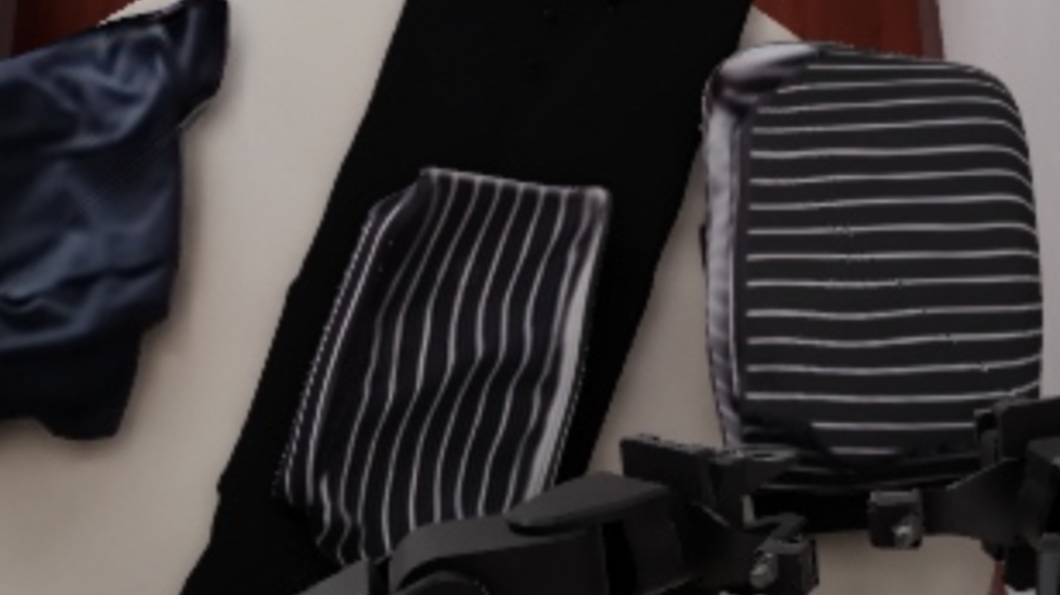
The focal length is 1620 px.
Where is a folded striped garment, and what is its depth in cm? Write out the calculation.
Location: (480, 366)
Endpoints: (323, 332), (574, 407)
Size in the image = sqrt((574 - 323)^2 + (407 - 332)^2) = 262 px
Actual size ≈ 17.5 cm
Depth = focal length * actual size / size in the image = 1620 * 17.5 / 262 = 108.2 cm
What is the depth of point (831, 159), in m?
1.02
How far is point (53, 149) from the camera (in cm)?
118.0
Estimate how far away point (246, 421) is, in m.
1.08
